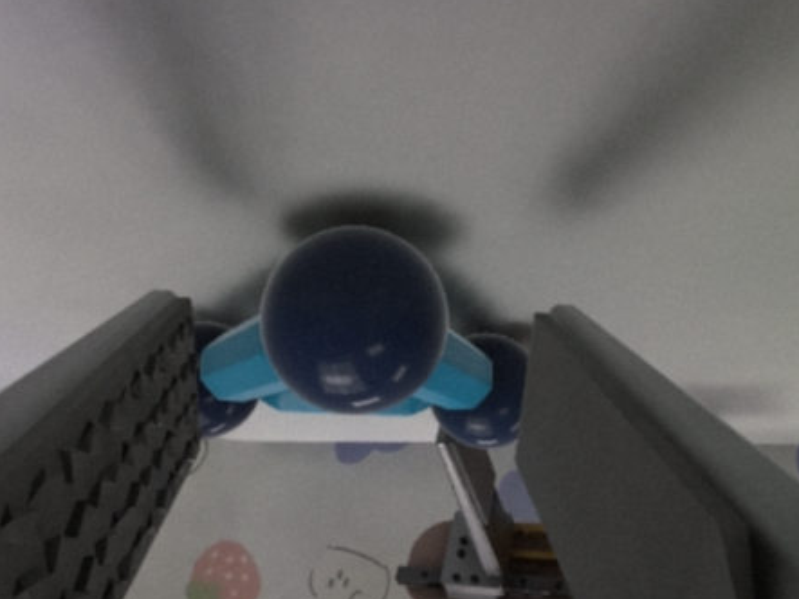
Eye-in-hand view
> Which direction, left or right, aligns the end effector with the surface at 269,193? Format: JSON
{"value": "left"}
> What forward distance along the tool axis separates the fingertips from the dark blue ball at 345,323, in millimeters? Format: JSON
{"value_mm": 6}
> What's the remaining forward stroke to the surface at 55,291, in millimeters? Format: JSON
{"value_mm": 68}
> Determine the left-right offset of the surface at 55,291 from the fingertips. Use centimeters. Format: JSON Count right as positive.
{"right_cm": -8.0}
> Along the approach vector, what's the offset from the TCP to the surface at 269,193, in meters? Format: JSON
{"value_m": 0.020}
